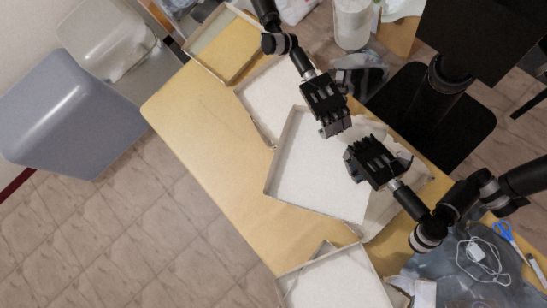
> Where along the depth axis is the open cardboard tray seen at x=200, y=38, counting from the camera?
1.71 meters
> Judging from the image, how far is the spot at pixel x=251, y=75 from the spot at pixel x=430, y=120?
0.82 meters
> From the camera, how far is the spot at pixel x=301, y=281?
1.18 meters
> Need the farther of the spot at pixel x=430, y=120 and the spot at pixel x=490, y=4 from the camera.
the spot at pixel x=430, y=120
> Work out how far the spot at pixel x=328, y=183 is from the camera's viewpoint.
1.10 meters
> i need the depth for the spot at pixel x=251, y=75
1.46 meters
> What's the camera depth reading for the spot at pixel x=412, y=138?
1.71 meters
